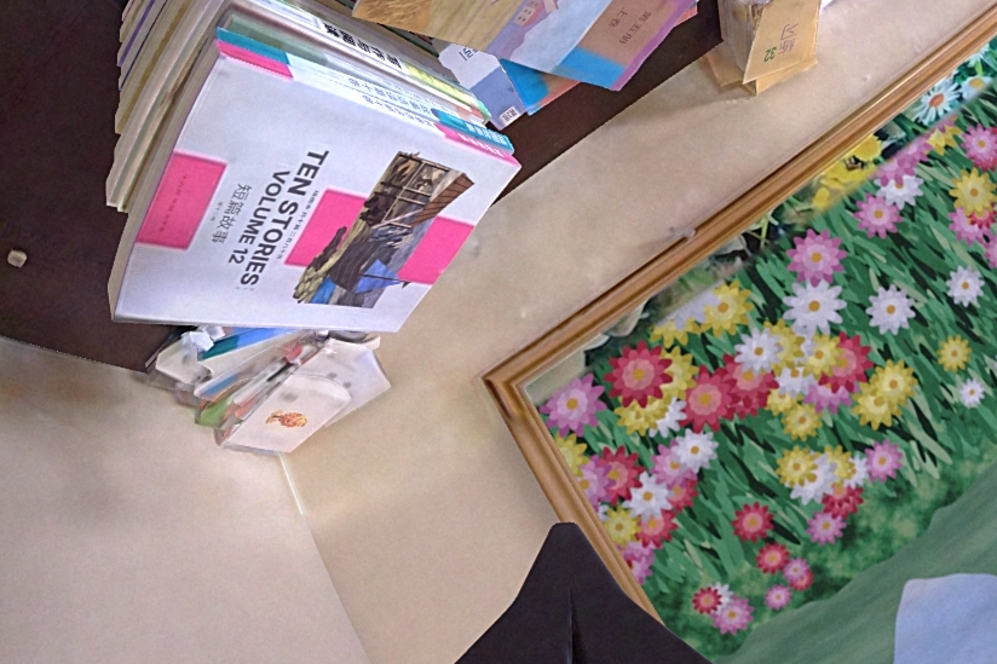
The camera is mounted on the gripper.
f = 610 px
How close are the fingertips to the book at (194, 28), distance-wise, in cm? Use a full sentence. -> Measured from the fingertips, the book at (194, 28) is 31.9 centimeters away.
